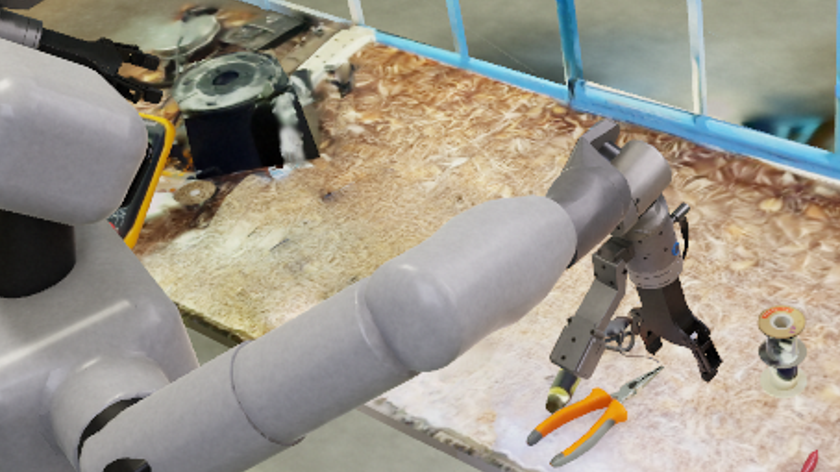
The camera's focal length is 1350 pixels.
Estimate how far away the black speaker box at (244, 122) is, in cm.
195.7
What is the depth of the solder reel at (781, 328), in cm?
148.3
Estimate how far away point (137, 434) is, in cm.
104.8
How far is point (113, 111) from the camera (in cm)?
113.6
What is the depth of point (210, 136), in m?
1.898
